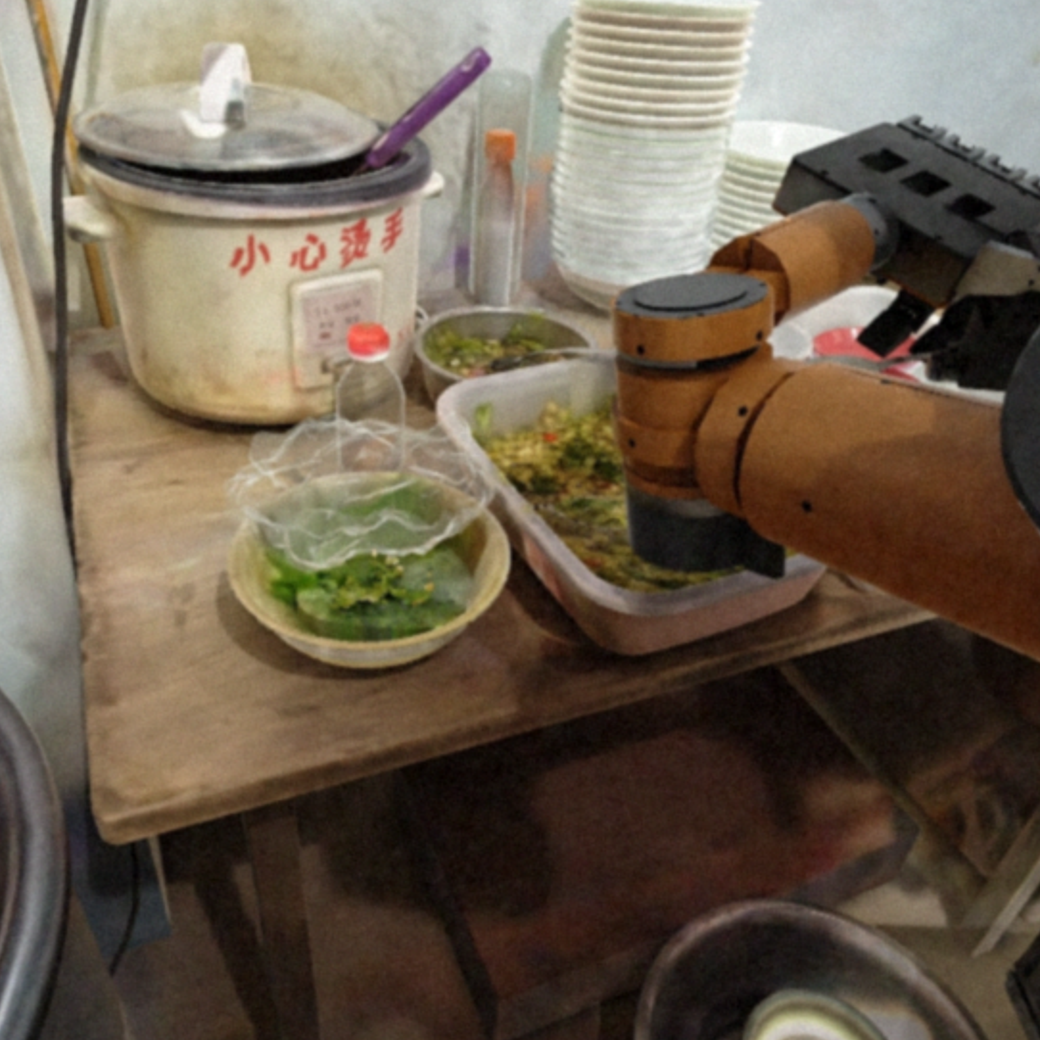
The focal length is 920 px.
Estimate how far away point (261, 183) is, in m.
0.885
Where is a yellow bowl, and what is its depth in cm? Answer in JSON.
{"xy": [260, 588], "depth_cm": 57.6}
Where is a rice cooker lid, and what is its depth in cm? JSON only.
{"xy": [296, 127], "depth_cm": 70.4}
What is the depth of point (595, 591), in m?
0.536
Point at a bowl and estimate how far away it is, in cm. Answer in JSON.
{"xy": [764, 1037], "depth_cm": 102.4}
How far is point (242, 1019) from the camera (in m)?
1.106
